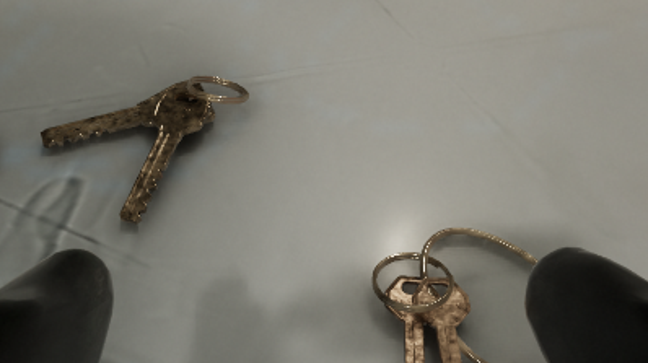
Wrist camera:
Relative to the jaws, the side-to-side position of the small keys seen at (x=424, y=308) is 3.1 centimetres to the right.
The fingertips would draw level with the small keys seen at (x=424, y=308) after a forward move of 4.5 centimetres.
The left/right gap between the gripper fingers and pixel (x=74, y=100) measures 8.7 centimetres to the left.
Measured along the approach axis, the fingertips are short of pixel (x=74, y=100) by 13.5 centimetres.
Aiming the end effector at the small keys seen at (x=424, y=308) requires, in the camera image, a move down.
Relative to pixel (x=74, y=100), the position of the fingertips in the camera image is lower.
